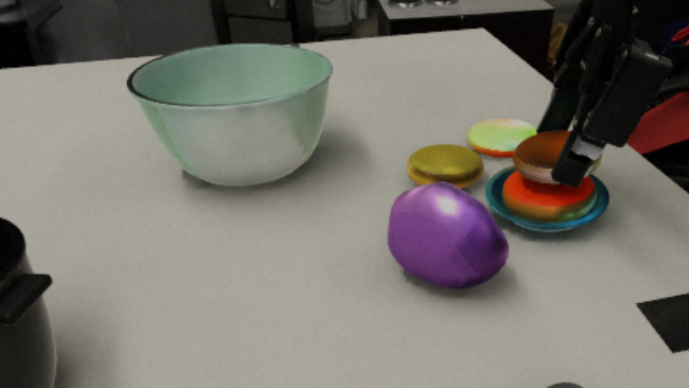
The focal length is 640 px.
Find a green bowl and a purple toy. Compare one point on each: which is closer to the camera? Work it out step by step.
Green bowl: at (234, 108), depth ~ 46.0 cm
Purple toy: at (472, 251), depth ~ 38.4 cm
Depths: 38.4 < 46.0
Closer: purple toy
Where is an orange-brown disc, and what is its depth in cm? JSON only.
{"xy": [532, 163], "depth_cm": 45.7}
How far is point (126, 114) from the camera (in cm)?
65.9
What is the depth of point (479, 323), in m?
0.391
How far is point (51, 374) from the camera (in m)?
0.339
